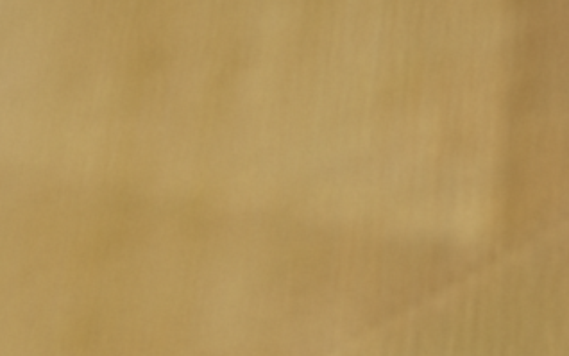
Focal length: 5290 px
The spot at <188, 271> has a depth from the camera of 184 cm.
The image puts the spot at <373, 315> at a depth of 182 cm.
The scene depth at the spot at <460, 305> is 182 cm.
